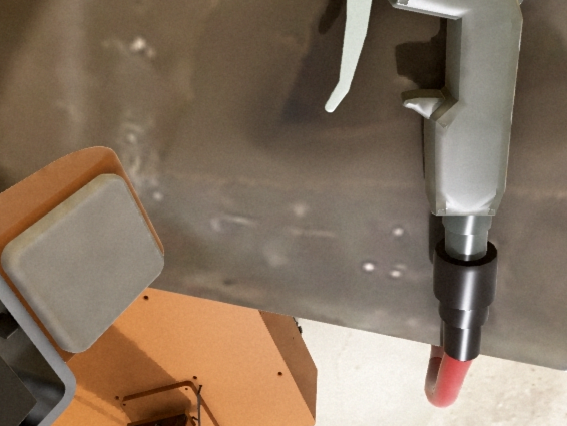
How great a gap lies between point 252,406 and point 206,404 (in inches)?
3.93

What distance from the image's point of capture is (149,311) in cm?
105.4

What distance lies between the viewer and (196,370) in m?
1.119

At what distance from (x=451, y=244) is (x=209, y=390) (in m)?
1.056

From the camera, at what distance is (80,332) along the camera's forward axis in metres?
0.089

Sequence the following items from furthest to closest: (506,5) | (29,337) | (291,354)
(291,354), (506,5), (29,337)

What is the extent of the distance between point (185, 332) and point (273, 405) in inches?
10.19

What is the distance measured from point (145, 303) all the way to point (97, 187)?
999mm

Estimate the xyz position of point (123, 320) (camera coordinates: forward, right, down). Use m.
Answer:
(1.070, -0.315, 0.211)

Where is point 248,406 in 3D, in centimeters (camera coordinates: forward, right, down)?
(115.7, -7.2, 41.5)

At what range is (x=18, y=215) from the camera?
8.6 centimetres

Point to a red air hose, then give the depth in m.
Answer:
[444, 379], 0.219 m

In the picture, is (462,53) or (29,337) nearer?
(29,337)

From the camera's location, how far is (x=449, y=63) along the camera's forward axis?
151mm

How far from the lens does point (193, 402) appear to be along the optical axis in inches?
44.99

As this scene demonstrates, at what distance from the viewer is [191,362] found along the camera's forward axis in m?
1.109

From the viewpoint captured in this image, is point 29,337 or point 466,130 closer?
point 29,337

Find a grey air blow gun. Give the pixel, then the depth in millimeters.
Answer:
(479,100), 145 millimeters

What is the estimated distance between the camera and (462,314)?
0.182 meters
